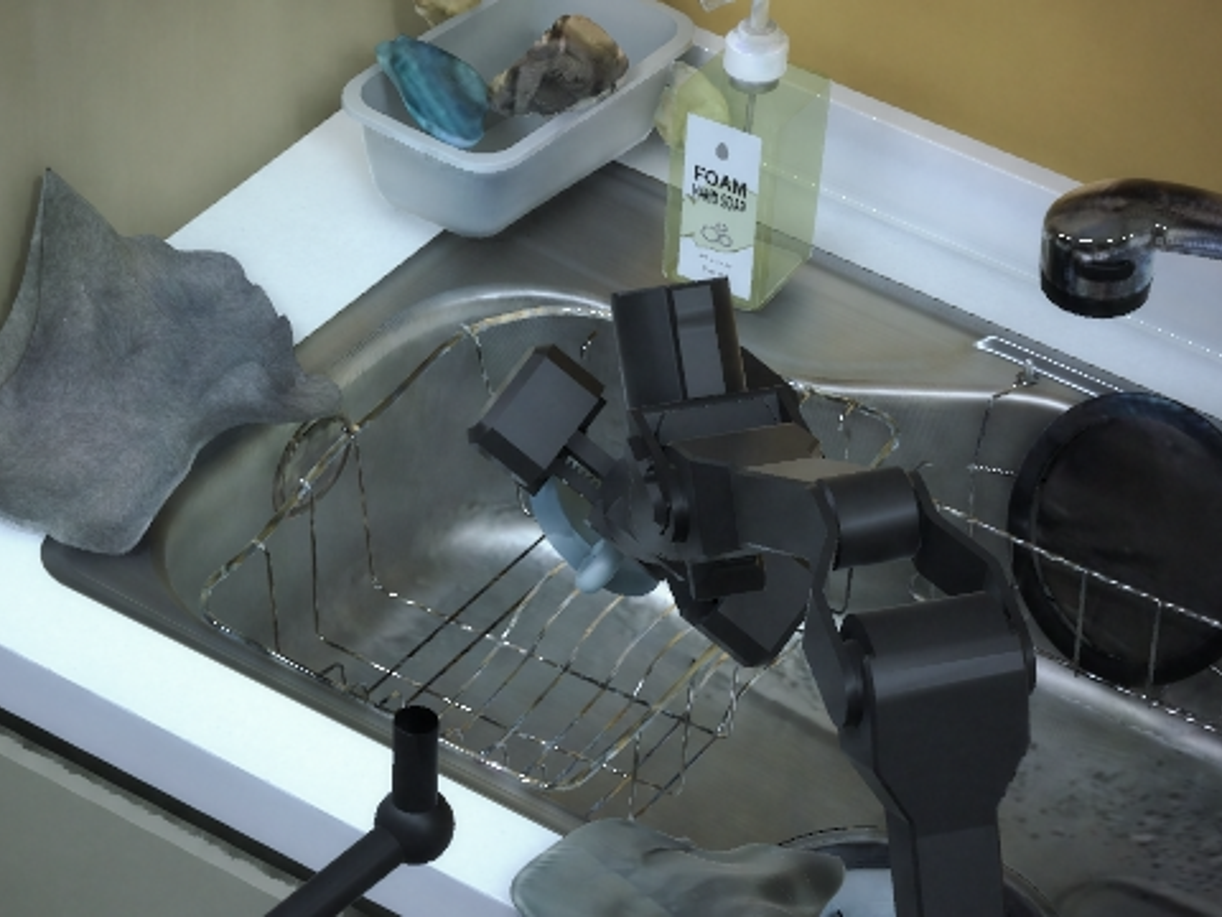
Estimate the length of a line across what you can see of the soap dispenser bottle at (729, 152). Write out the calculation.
Real size ≈ 8.8 cm
Edges: (669, 145), (822, 163)
Size in pixels = sqrt((822 - 669)^2 + (163 - 145)^2) = 154 px
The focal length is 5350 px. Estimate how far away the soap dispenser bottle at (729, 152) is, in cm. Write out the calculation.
Depth = focal length * real size / size in pixels = 5350 * 8.8 / 154 = 305.7 cm
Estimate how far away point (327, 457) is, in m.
2.87
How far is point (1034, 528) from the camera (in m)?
2.99
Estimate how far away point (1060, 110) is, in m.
2.97
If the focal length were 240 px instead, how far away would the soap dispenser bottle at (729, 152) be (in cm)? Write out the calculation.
Depth = focal length * real size / size in pixels = 240 * 8.8 / 154 = 13.7 cm
